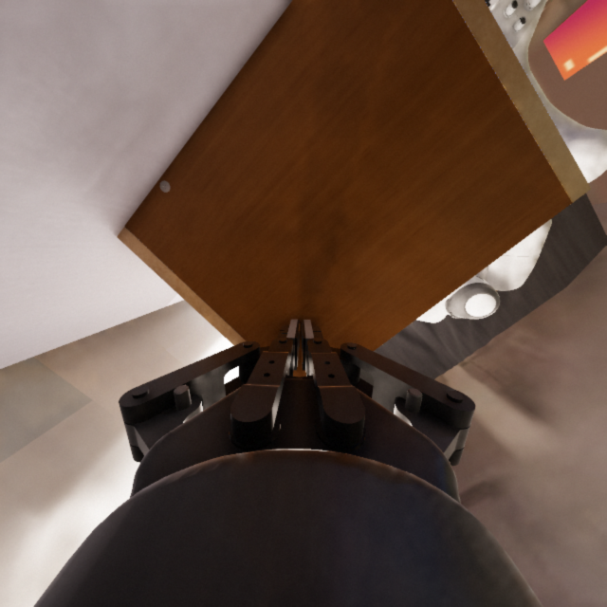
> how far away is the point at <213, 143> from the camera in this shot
about 136 millimeters
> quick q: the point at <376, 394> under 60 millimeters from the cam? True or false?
false
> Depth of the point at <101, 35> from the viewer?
about 75 millimeters
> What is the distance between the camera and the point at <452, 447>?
about 69 millimeters
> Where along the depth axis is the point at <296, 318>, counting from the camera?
about 165 millimeters
